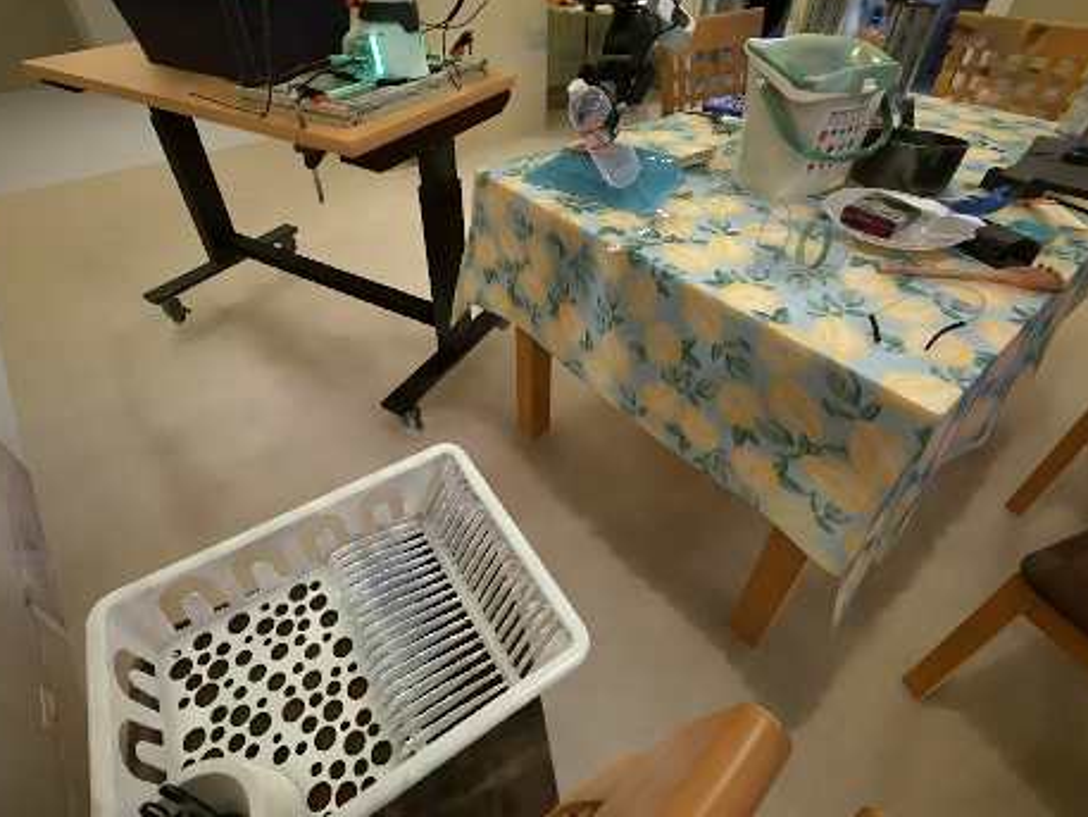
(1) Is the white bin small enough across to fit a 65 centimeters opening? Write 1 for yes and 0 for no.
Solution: 1
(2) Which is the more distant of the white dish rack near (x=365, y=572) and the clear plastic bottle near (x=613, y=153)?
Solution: The clear plastic bottle.
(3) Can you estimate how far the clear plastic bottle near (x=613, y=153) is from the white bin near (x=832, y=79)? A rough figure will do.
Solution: 36 centimeters.
